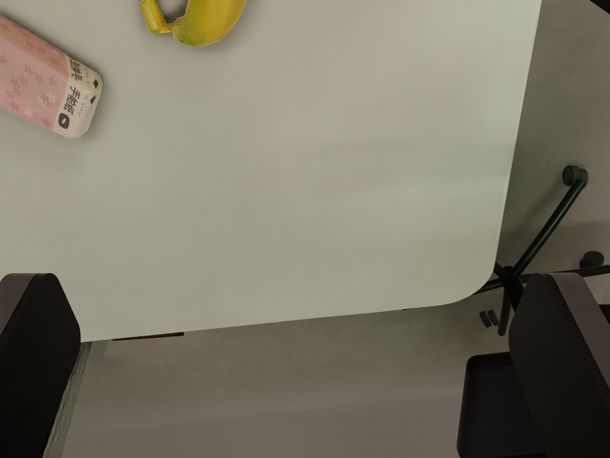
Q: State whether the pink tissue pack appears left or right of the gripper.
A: Left
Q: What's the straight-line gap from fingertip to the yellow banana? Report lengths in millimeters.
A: Approx. 263 mm
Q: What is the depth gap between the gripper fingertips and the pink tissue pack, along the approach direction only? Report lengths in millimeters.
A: Approx. 252 mm
